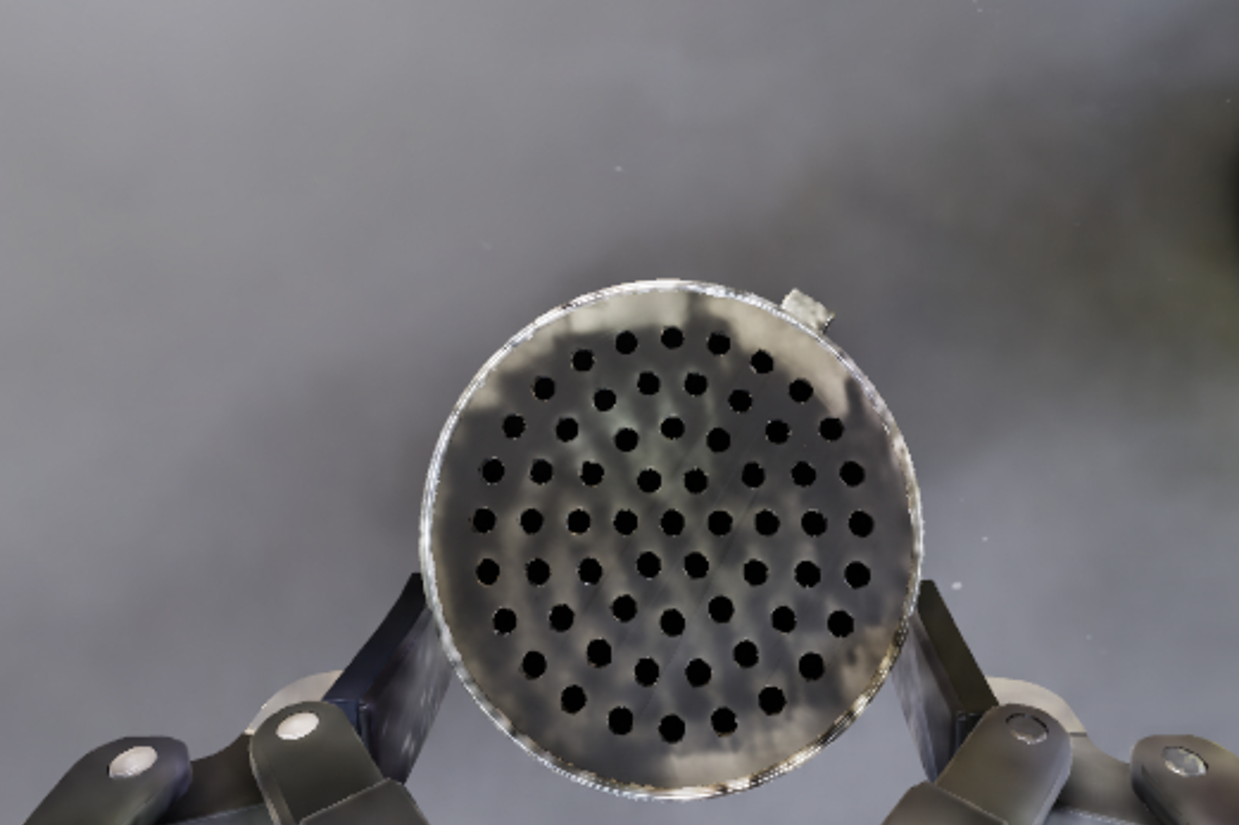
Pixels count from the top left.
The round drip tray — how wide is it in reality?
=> Somewhere near 9.2 cm.
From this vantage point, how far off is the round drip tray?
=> Maybe 15.2 cm.
